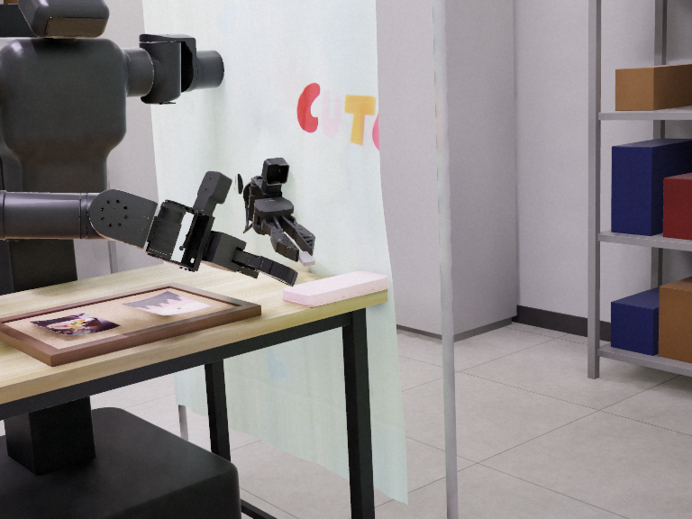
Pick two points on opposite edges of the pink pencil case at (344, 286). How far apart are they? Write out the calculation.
Actual size: about 20.7 cm
Endpoints: (282, 300), (387, 277)
Size in pixels = sqrt((387 - 282)^2 + (300 - 277)^2) = 107 px
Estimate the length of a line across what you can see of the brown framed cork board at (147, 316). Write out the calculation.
Actual size: about 40.5 cm
Endpoints: (10, 346), (236, 298)
Size in pixels = sqrt((236 - 10)^2 + (346 - 298)^2) = 231 px
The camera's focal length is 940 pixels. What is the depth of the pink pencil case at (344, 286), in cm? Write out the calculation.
Depth = focal length * actual size / size in pixels = 940 * 20.7 / 107 = 181.9 cm
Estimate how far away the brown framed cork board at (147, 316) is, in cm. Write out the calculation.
Depth = focal length * actual size / size in pixels = 940 * 40.5 / 231 = 164.8 cm
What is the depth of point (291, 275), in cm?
160.9
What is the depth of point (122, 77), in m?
1.853
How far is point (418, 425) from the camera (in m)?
3.064
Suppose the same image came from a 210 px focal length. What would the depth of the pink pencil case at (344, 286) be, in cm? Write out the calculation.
Depth = focal length * actual size / size in pixels = 210 * 20.7 / 107 = 40.6 cm
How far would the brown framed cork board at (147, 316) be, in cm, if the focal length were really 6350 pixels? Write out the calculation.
Depth = focal length * actual size / size in pixels = 6350 * 40.5 / 231 = 1113.3 cm
